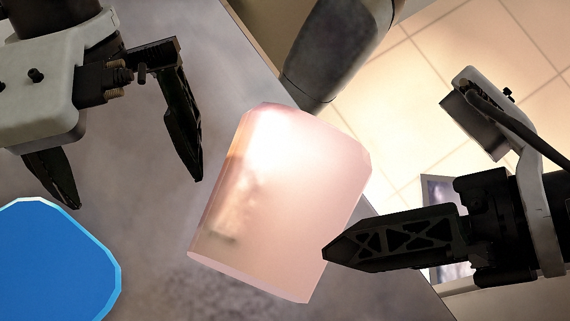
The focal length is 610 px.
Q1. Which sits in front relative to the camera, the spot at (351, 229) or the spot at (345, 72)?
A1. the spot at (351, 229)

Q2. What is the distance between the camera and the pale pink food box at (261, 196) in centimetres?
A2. roughly 40.9 cm

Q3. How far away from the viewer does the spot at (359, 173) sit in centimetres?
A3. roughly 42.8 cm

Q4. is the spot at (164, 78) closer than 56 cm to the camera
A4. yes

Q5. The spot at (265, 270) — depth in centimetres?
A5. roughly 40.0 cm

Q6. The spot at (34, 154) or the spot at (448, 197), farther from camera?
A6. the spot at (448, 197)

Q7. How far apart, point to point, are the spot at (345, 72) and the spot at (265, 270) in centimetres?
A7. roughly 43.2 cm

